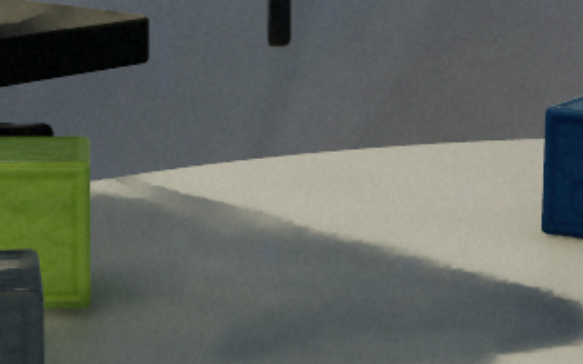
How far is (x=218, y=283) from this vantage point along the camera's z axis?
87.8 centimetres

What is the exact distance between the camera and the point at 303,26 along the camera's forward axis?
2.04 m

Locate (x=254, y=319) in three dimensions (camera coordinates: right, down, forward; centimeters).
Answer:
(-1.3, 4.9, 82.7)

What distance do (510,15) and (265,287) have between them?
1.07 metres

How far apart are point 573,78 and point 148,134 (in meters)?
0.47

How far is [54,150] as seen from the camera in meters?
0.85

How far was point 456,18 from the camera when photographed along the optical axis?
1941mm

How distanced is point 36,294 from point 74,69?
0.58 m

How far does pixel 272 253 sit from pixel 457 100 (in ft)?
3.41

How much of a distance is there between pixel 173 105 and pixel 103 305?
1309 millimetres

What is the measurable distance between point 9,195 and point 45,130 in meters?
0.25

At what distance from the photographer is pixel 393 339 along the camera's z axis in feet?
2.63

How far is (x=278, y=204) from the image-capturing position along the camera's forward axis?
1018mm

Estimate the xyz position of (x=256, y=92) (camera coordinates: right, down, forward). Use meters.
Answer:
(-0.032, -0.080, 2.086)

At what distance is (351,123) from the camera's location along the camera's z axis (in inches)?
79.73

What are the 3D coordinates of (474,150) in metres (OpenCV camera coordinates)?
(0.091, -0.016, 1.148)

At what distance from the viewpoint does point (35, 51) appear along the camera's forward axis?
47.02 inches

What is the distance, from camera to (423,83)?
1.97m
